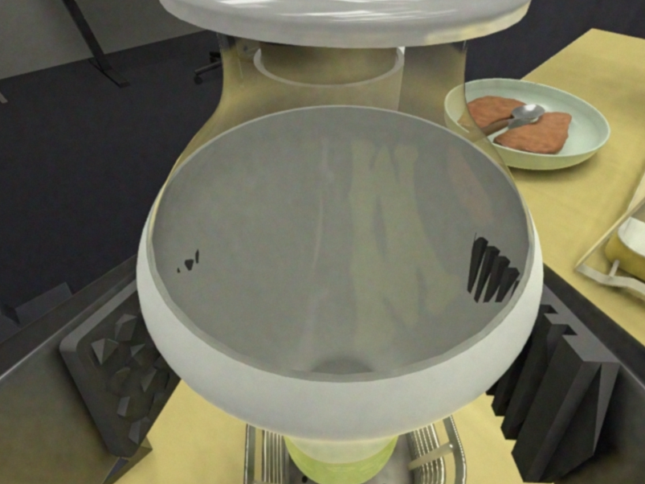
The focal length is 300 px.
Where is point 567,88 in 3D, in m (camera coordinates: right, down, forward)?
(0.426, -0.264, 0.484)

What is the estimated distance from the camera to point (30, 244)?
4.480 feet

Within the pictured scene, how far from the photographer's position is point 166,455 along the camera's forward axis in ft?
0.645

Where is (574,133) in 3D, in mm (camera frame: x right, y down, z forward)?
(349, -148, 384)

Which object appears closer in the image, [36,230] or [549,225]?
[549,225]

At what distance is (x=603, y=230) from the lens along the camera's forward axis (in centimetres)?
28.2

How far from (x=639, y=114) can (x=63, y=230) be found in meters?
1.858

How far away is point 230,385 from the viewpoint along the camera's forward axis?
0.103 ft

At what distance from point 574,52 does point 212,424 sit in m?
0.873

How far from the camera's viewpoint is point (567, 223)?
0.291 meters

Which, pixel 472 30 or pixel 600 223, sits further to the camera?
pixel 600 223

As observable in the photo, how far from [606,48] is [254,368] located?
0.936 m

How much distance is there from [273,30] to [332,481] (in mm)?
166

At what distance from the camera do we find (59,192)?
1578 millimetres

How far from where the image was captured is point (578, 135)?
38.0 cm

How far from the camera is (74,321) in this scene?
1.59 inches

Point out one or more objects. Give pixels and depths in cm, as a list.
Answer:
- spoon (520, 111): 40.3 cm

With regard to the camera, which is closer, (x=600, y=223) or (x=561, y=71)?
(x=600, y=223)
